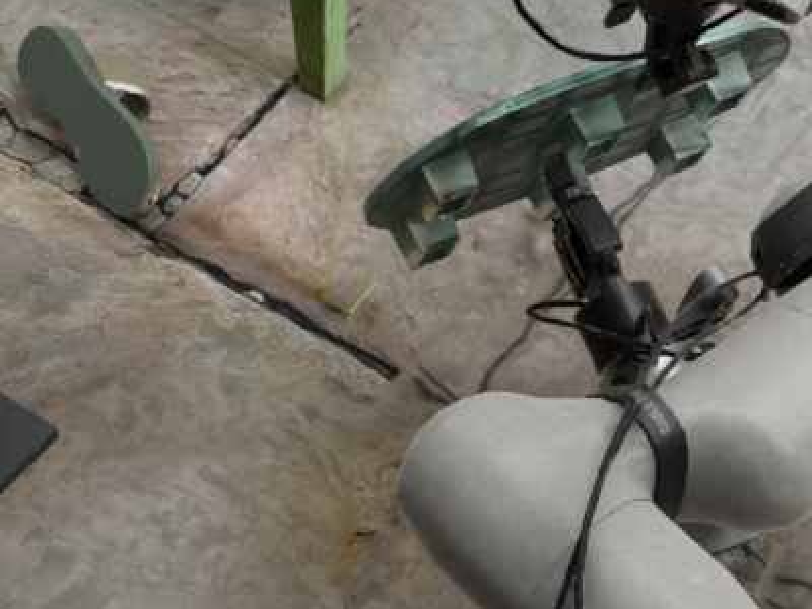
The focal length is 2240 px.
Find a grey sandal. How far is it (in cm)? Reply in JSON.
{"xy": [102, 118], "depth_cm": 222.7}
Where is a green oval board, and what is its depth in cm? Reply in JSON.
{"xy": [445, 171], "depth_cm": 179.4}
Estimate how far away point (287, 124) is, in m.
2.332
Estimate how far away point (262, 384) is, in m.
2.115
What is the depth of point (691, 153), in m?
1.997
